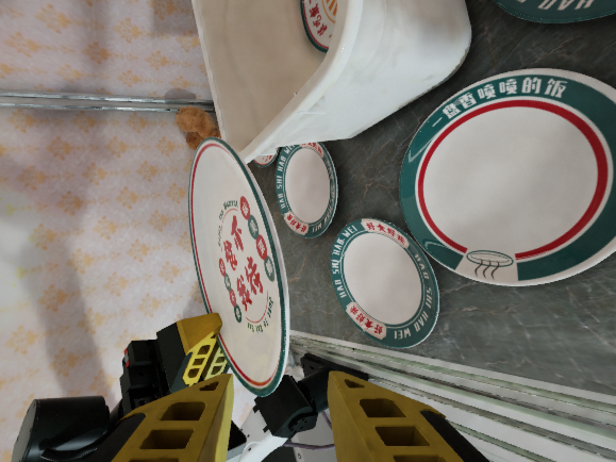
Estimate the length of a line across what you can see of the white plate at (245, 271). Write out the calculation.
True size ≈ 16.3 cm
Edge pixels: (214, 137), (265, 395)
Apparent size = √((265 − 214)² + (395 − 137)²) = 263 px
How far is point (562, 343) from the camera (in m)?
0.24
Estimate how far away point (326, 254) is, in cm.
50.6
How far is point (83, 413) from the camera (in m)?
0.27
